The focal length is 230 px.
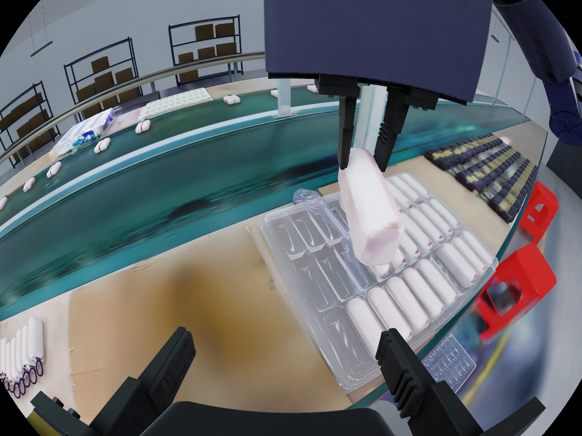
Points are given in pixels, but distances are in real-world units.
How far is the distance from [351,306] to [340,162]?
0.775 ft

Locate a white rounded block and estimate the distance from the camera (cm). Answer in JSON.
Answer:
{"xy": [365, 197], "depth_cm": 14.5}

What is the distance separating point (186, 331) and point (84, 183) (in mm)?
967

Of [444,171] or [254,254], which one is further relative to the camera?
[444,171]

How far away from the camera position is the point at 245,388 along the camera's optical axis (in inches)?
10.24

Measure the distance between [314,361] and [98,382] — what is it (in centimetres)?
38.1

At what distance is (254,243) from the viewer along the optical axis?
449 millimetres

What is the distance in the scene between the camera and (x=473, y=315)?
1039 mm

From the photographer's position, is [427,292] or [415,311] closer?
[415,311]

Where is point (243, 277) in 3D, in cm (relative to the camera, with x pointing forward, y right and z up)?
(39.4, -8.5, -10.7)

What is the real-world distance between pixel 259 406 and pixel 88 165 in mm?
1146

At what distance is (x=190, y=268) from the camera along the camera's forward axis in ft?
1.321

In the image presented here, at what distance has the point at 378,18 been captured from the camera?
0.085 meters

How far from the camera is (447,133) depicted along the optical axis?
3.163 ft

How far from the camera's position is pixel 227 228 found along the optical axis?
0.480 meters

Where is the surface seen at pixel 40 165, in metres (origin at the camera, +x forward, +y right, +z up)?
(0.832, -1.676, 0.351)

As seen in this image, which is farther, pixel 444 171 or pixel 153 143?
pixel 153 143

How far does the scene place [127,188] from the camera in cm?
61.5
